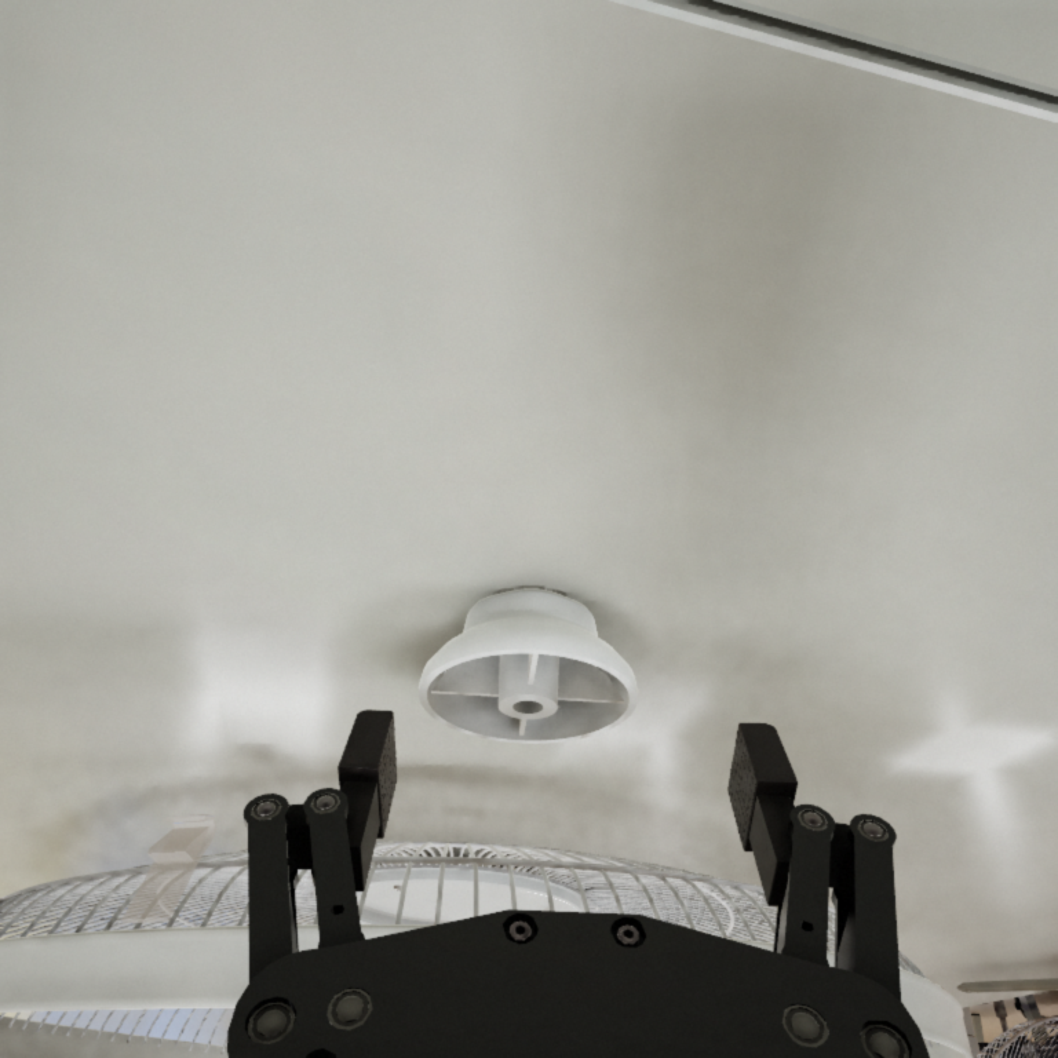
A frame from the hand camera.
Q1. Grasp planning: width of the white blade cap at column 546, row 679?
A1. 1.8 inches

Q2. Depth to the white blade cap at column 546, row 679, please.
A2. 7.6 inches

